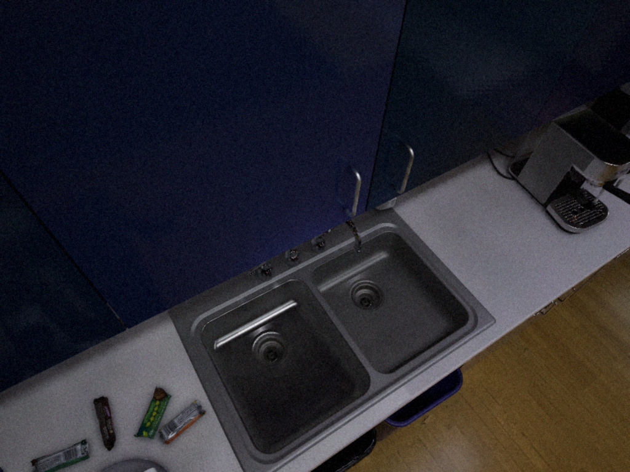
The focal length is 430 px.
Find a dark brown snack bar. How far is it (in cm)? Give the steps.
Pixel: (103, 417)
Edge pixels: (99, 397), (112, 448)
Apparent span = √((112 − 99)² + (448 − 397)²) = 53 px
Real span ≈ 13.7 cm
Depth = focal length × real span / apparent span = 430 × 13.7 / 53 = 111.2 cm
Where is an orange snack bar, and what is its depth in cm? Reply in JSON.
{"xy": [181, 422], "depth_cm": 109.6}
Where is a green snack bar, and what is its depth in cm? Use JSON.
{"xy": [79, 452], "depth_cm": 105.5}
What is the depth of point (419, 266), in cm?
146.8
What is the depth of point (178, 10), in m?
0.368
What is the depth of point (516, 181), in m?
1.656
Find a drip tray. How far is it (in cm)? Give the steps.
Pixel: (563, 213)
Edge pixels: (554, 222), (601, 202)
Apparent span = √((601 − 554)² + (222 − 202)²) = 51 px
Real span ≈ 19.1 cm
Depth = focal length × real span / apparent span = 430 × 19.1 / 51 = 161.0 cm
